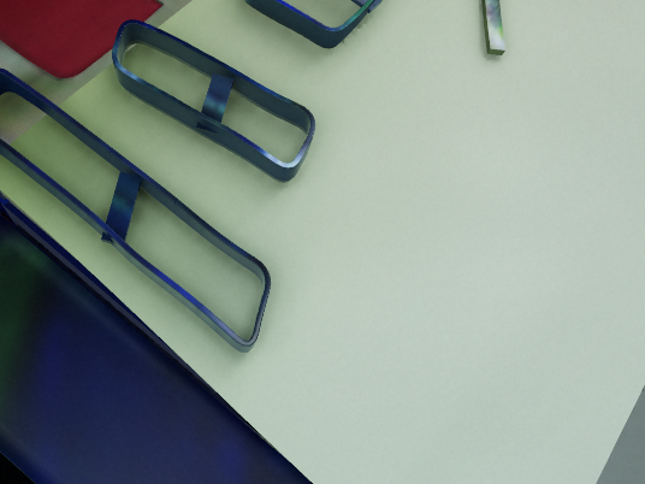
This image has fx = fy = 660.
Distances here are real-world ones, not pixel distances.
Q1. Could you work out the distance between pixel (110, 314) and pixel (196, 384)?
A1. 8.9 centimetres

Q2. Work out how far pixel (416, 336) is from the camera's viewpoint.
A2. 50.6 centimetres

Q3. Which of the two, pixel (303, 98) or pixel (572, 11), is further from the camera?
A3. pixel (572, 11)

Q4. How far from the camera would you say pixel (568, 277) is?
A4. 54.5 centimetres

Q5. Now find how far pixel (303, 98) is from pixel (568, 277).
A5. 27.0 centimetres

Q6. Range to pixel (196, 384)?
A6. 53.0 centimetres

